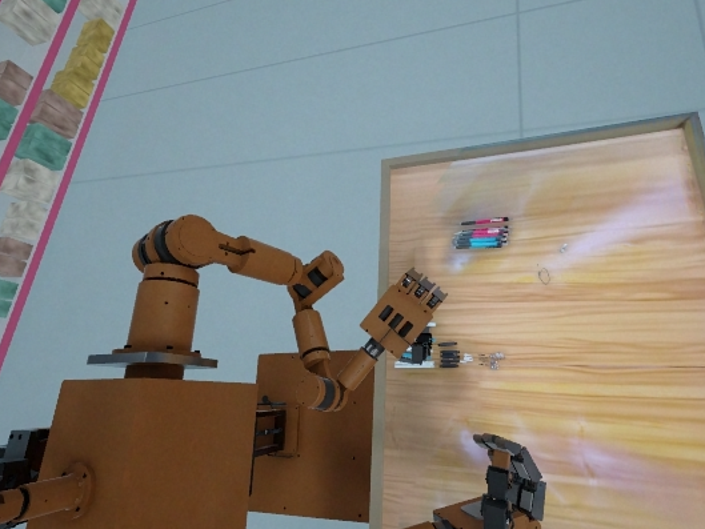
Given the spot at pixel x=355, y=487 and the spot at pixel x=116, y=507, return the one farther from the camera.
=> the spot at pixel x=355, y=487
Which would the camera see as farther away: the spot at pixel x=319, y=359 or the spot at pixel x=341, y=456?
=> the spot at pixel x=341, y=456
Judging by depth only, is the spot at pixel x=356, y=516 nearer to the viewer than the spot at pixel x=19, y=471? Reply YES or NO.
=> NO
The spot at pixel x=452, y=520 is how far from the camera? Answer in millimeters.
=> ~588 mm
